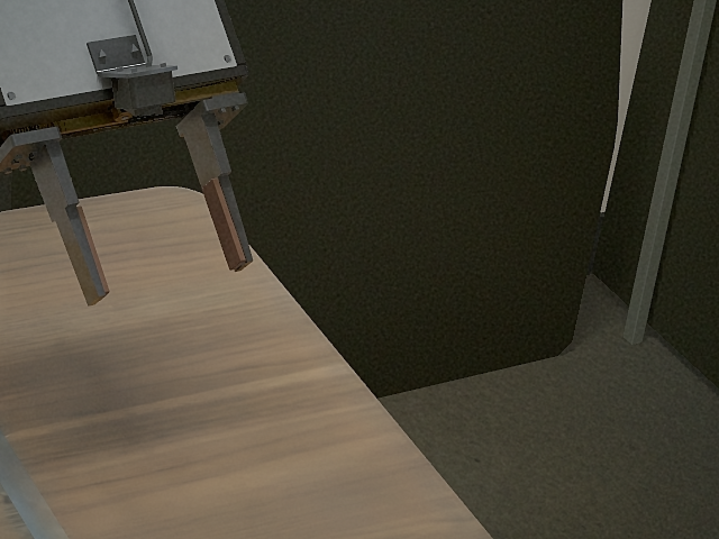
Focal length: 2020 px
<question>How far away does the spot at (378, 40) sit from the point where this was shot?</question>
<answer>2.32 m.</answer>
<question>depth of the spot at (120, 441)</question>
<answer>1.09 m.</answer>
<question>Work out how far the spot at (454, 222) is from the camera's viewpoint.</question>
<answer>2.53 m.</answer>
<question>Give me the range from the camera to the spot at (513, 526).</question>
<answer>2.45 m.</answer>
<question>What distance separates the spot at (112, 473) from the camera?</question>
<answer>1.06 m.</answer>
<question>In this picture, how far from the camera is the spot at (699, 234)?</question>
<answer>2.69 m.</answer>
<question>If you measured straight from the spot at (513, 526) to the spot at (112, 473) with a ruler, what would you get?</question>
<answer>1.44 m.</answer>
